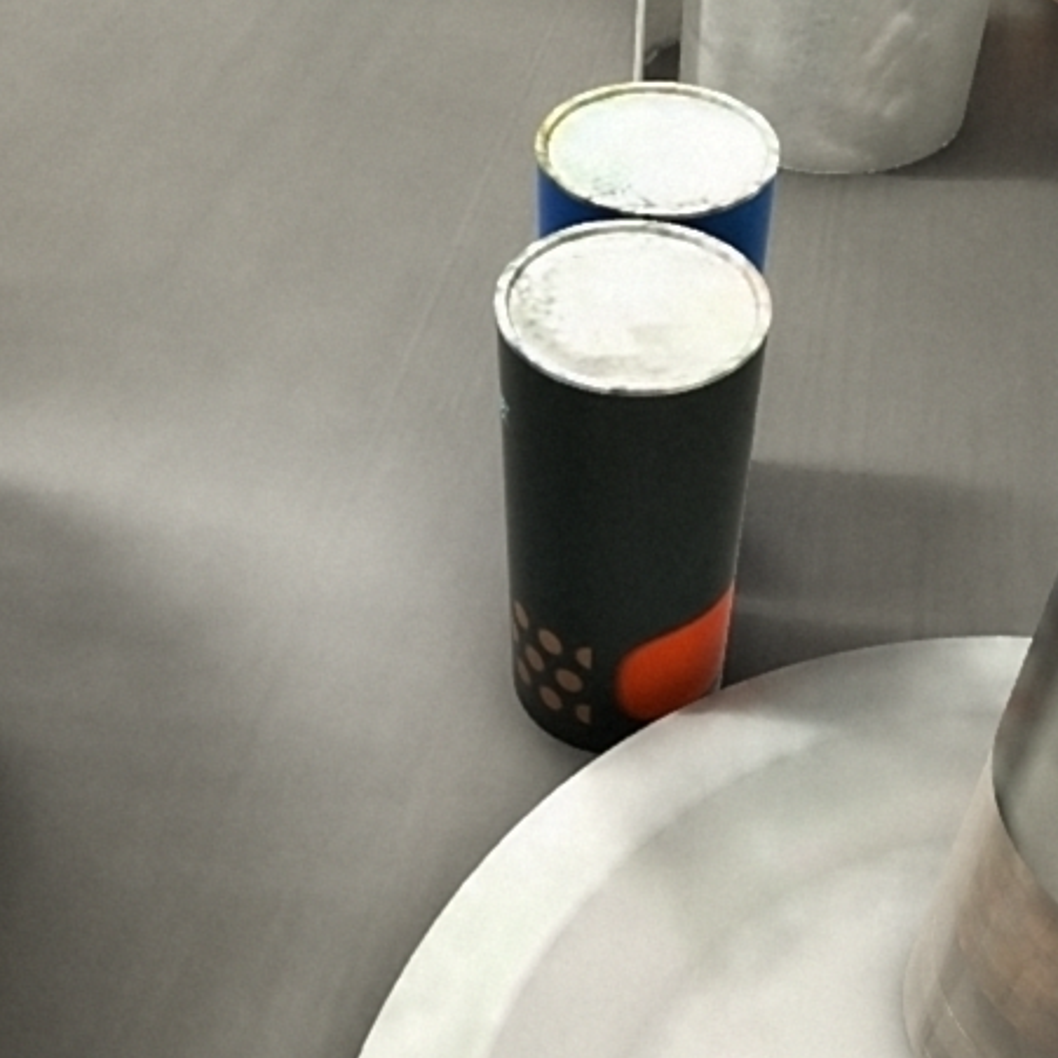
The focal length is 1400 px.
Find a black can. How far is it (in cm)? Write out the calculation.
Position in the image: (615, 568)
Endpoints: (504, 487), (745, 487)
Size in pixels = 745 - 504 = 241 px
Real size ≈ 3.8 cm
Distance from the camera = focal length × real size / size in pixels = 1400 × 3.8 / 241 = 22.1 cm
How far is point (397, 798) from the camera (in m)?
0.252
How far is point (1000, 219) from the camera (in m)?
0.375
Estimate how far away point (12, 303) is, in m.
0.344
